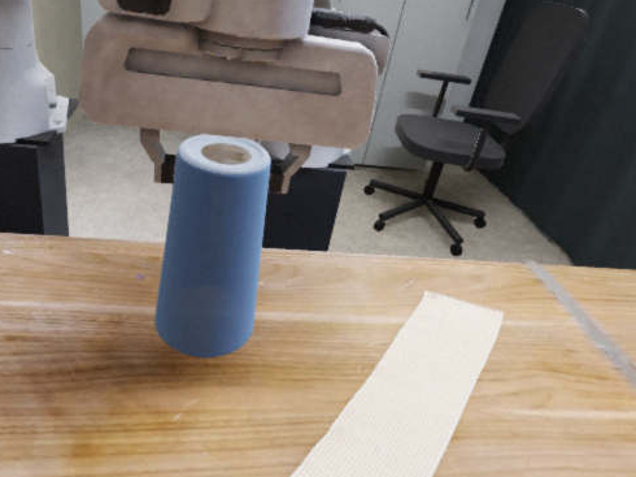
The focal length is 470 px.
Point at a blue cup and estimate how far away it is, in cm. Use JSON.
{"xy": [200, 304], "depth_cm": 36.7}
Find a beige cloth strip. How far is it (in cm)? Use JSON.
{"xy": [367, 472], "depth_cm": 34.0}
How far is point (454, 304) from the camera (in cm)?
51.7
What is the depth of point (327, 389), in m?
0.40
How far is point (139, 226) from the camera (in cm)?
206.3
